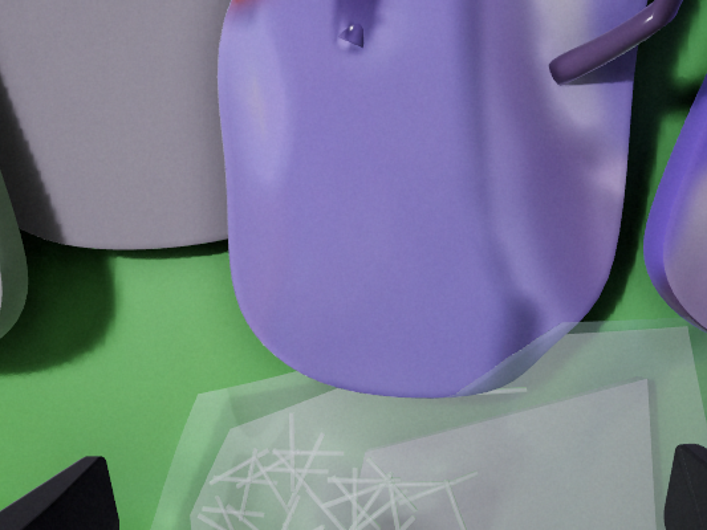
The distance from the surface at [673, 502] to the surface at [476, 370] is 5 centimetres.
The scene depth at the surface at [122, 227] is 15 centimetres.
The actual distance between the surface at [122, 227] and the surface at [443, 107] is close to 6 centimetres.
